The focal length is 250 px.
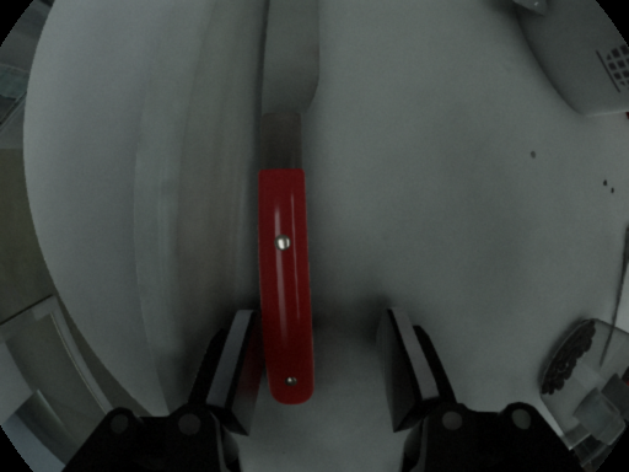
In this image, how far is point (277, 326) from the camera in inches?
2.89

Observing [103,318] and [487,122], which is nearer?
[487,122]

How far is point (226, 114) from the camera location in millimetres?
68

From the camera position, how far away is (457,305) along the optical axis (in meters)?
0.09

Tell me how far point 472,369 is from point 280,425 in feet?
0.32

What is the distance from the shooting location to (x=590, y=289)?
0.285 ft

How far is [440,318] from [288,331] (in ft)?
0.19

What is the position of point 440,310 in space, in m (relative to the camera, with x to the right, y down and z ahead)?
(0.048, 0.029, 0.086)

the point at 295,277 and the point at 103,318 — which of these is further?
the point at 103,318

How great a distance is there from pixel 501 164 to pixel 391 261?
0.190 feet

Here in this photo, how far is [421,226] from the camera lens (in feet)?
0.26

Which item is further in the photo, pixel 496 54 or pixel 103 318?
pixel 103 318

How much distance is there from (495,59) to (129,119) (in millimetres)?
151

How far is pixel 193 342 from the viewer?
0.223ft

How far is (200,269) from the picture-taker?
0.07 metres

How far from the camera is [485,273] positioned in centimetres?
8.3

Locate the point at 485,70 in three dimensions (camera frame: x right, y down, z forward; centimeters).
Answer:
(6.6, -6.4, 6.7)
